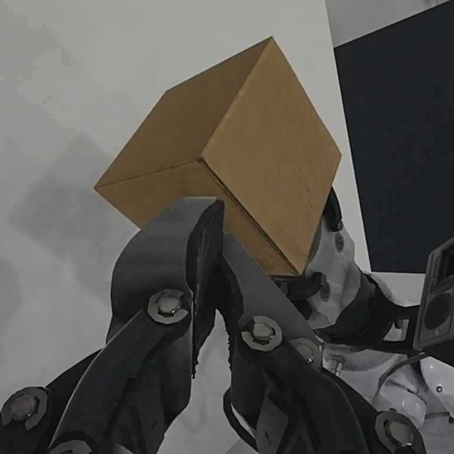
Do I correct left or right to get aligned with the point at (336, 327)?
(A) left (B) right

B

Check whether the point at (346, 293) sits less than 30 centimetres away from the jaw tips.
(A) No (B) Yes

B

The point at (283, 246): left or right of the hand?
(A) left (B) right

B

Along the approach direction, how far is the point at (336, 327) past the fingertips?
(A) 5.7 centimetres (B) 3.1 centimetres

A

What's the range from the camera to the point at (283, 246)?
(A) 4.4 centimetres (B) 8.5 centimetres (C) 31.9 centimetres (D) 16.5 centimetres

D

